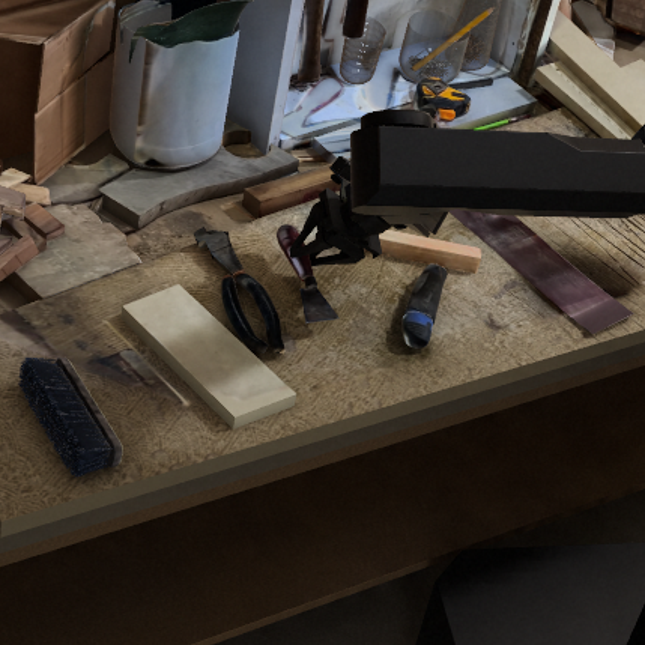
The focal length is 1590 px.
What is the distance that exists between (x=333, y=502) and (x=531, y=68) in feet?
2.630

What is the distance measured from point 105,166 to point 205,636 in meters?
0.714

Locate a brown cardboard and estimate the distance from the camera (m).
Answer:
[80, 112], 2.281 m

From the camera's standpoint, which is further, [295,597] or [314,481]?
[314,481]

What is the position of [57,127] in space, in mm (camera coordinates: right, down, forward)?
(-370, -274, 2235)

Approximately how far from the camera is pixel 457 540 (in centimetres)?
260.9

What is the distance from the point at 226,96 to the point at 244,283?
0.321m

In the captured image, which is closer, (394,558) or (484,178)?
(484,178)

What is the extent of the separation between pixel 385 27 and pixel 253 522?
2.758ft

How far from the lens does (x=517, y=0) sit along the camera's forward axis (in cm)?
263.3

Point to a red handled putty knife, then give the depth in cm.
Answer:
[311,311], 208.7 cm

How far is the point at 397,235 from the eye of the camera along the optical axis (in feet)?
7.369

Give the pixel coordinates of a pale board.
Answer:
[227, 366]

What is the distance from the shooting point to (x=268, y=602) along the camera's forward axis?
2.452 meters

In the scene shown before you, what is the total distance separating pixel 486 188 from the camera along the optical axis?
5.719 feet

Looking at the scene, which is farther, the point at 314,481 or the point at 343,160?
the point at 314,481

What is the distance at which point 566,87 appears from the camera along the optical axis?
8.611ft

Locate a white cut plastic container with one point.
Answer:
(146, 125)

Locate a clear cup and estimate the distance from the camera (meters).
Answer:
(421,47), 2.558 meters

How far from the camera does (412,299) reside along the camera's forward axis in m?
2.142

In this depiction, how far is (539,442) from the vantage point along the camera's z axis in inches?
110.88

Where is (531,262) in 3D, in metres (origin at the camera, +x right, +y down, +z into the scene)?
(0.301, -0.087, 2.290)
